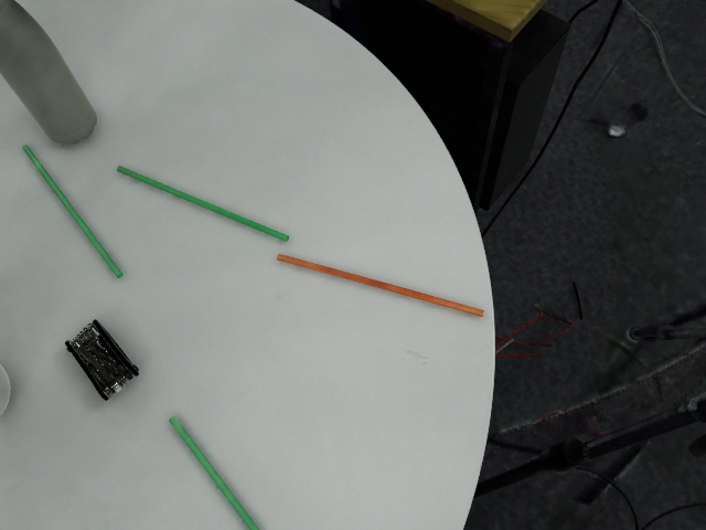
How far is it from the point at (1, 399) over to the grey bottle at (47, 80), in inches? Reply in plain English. That's roughly 14.4in.
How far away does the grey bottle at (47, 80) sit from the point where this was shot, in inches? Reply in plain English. It's about 31.4in away.
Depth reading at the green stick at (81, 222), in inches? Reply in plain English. Close to 33.0in.
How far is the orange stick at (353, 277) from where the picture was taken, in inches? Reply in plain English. Depth: 30.9in.
